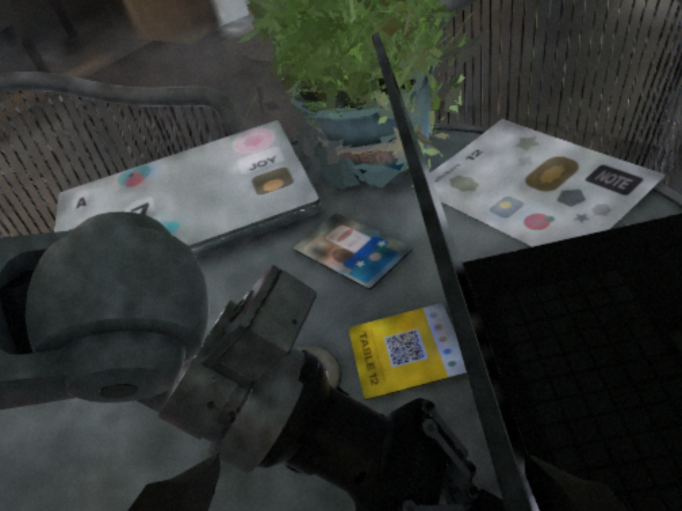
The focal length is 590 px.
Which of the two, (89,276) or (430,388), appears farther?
(430,388)

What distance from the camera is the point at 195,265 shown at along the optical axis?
329mm

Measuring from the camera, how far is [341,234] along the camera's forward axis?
2.105ft

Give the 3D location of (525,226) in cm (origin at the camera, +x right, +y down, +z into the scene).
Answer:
(18.7, -2.9, 59.3)

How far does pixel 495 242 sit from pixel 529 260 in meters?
0.060

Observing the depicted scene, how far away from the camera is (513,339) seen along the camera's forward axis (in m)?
0.472

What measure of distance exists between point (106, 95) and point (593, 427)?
107.5cm

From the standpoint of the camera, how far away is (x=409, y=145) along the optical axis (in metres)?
0.289

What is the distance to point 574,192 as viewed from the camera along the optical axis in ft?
2.014

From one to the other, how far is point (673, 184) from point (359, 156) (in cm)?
37.9

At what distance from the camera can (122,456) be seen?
0.495 m

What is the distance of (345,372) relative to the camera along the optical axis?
1.671ft

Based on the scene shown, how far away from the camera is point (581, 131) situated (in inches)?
76.25

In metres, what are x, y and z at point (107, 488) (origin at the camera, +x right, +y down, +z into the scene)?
(-0.187, 0.187, 0.475)

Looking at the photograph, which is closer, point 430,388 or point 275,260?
point 430,388

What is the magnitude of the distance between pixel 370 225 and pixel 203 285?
0.341 metres

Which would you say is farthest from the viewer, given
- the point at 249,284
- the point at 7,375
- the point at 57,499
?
the point at 249,284
